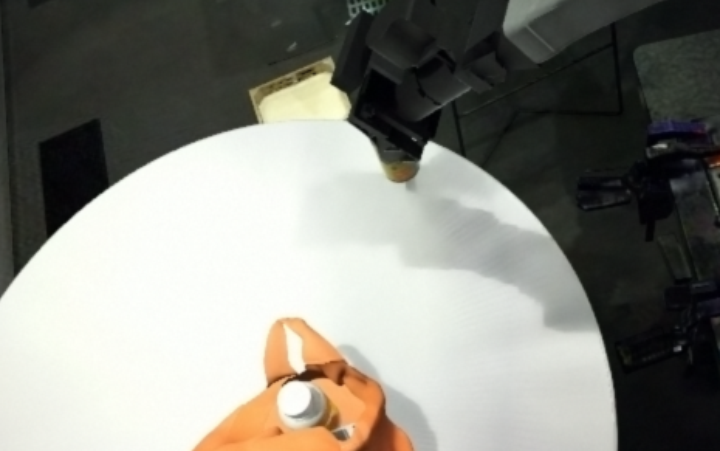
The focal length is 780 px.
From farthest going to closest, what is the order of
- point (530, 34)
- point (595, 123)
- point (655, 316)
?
point (595, 123) > point (655, 316) > point (530, 34)

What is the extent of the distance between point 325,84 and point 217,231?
1546mm

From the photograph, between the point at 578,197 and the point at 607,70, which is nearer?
the point at 578,197

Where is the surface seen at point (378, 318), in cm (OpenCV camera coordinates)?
(2.3, 11.7, 99.2)

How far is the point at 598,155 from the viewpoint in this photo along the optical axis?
2.214 m

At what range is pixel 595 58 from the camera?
2373mm

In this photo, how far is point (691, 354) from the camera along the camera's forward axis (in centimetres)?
94.8

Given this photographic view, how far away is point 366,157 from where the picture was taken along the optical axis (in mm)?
1125

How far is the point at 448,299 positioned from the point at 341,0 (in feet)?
6.584

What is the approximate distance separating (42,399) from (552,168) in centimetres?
157.6

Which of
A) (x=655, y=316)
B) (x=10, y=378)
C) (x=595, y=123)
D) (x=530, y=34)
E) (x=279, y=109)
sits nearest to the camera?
(x=530, y=34)

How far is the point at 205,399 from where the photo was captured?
3.280 feet

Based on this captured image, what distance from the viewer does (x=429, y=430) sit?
35.56 inches

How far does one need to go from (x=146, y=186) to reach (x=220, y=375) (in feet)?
1.177

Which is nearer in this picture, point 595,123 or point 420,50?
point 420,50

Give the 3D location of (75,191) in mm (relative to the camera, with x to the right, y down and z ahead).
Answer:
(-981, -118, 2669)

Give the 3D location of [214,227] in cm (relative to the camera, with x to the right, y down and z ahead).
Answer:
(-21.2, 0.2, 113.6)

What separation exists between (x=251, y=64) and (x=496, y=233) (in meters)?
1.906

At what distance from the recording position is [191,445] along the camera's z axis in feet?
3.190

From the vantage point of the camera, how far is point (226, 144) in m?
1.210

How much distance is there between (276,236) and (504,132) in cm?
136.7

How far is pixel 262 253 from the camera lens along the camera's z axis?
1.089m

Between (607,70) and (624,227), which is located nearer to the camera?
(624,227)
